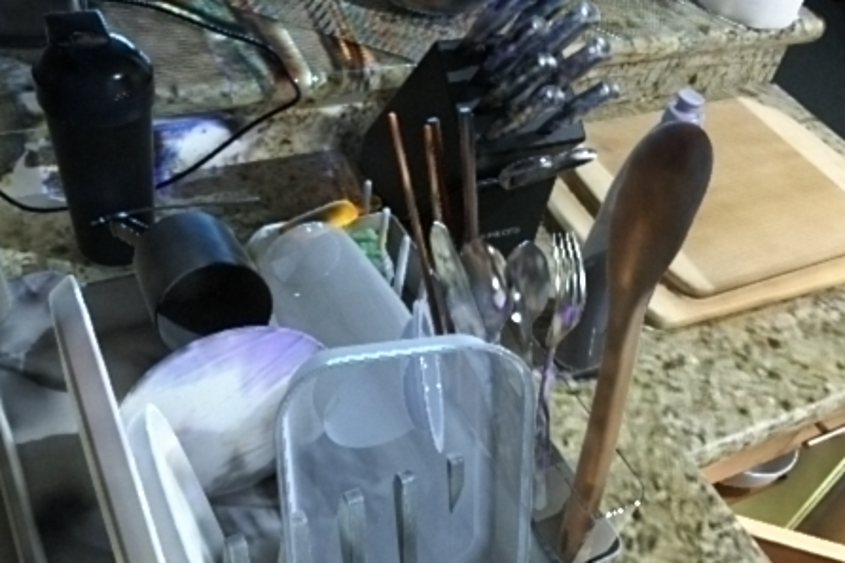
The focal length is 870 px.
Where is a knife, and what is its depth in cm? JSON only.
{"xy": [497, 59], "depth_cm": 71.1}
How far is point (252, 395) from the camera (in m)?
0.59
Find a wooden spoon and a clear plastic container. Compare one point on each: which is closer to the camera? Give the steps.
Wooden spoon: at (658, 190), depth ≈ 47.5 cm
Clear plastic container: at (341, 412), depth ≈ 54.0 cm
Compare the depths: 47.5 < 54.0
Answer: wooden spoon
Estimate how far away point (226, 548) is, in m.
0.51
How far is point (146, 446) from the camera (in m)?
0.40
